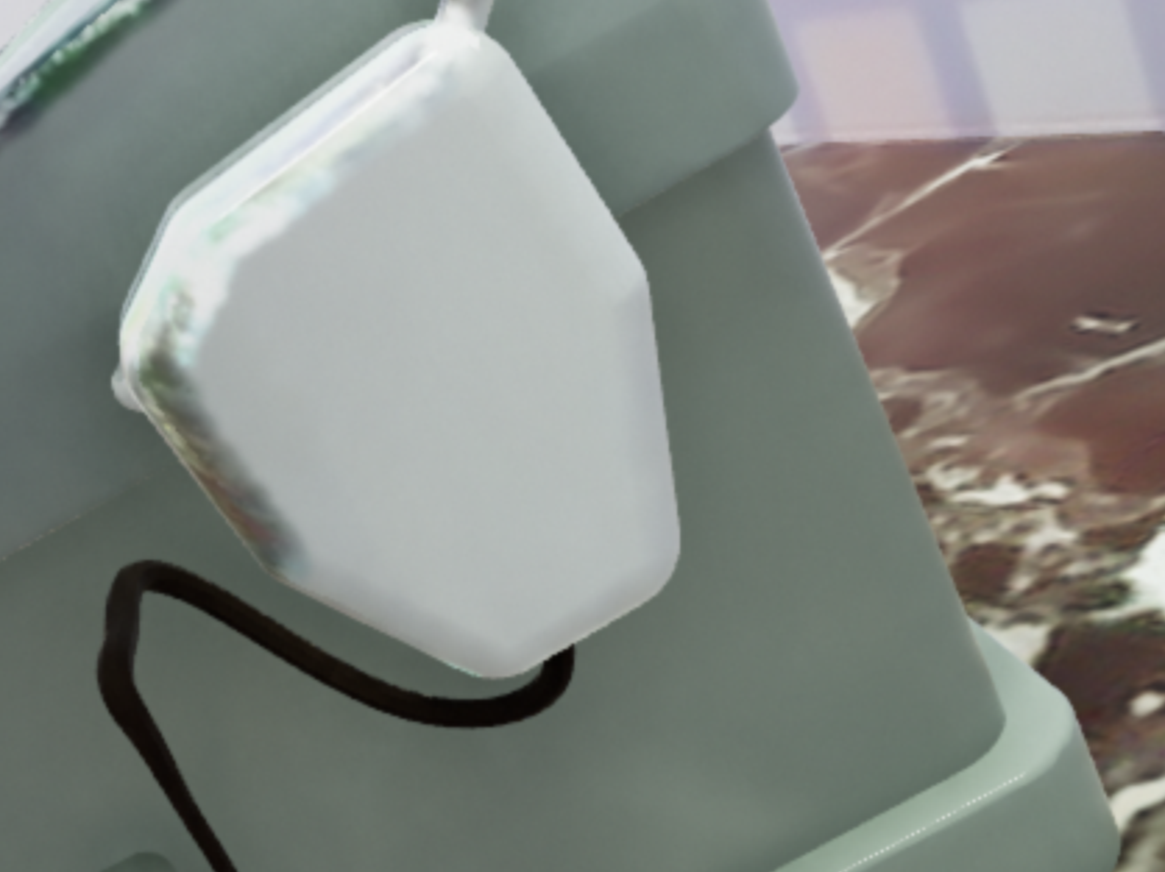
the white hexagonal toy attachment seen at (472,338)_width (millimetres) = 55
estimated depth of the white hexagonal toy attachment seen at (472,338) (millimetres) = 157
